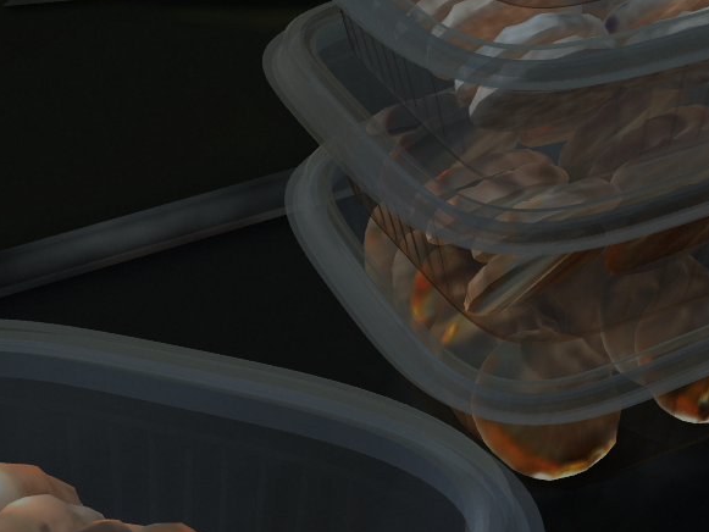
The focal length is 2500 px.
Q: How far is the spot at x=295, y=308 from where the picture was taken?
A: 0.751 metres
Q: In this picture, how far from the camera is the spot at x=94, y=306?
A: 0.754 metres
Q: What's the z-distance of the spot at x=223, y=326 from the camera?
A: 0.744 metres
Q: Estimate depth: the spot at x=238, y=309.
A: 0.751 metres
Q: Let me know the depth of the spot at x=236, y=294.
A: 0.758 metres
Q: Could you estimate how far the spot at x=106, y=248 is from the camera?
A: 0.773 metres
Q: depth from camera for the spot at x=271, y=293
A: 0.758 metres
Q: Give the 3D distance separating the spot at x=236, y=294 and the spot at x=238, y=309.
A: 0.008 metres
